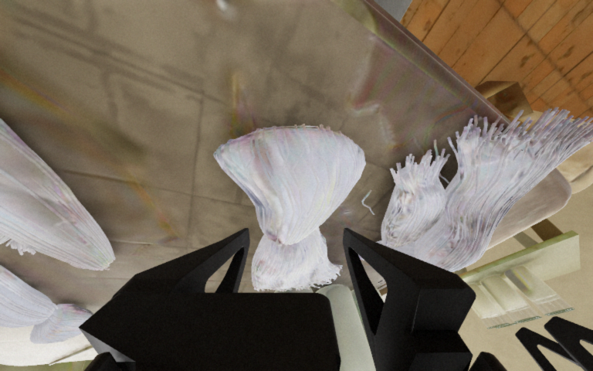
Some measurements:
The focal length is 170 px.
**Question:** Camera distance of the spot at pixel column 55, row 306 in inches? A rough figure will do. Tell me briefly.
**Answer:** It's 8 in away.

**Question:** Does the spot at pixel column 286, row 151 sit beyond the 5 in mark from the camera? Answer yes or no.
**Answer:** no

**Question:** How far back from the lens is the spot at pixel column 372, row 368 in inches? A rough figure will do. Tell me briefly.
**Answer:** Around 10 in.

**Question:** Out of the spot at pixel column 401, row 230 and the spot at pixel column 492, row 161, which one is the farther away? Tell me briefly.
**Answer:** The farther one is the spot at pixel column 401, row 230.

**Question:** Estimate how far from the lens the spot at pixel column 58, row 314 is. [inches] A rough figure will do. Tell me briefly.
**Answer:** Looks like 9 in.

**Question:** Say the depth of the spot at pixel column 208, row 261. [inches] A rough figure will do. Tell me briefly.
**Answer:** Depth: 3 in.

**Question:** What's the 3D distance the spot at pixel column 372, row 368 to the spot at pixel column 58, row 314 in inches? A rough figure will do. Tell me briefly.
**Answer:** Roughly 17 in in a straight line.

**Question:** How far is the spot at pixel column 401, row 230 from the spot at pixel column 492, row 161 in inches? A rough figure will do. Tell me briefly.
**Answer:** Roughly 4 in in a straight line.

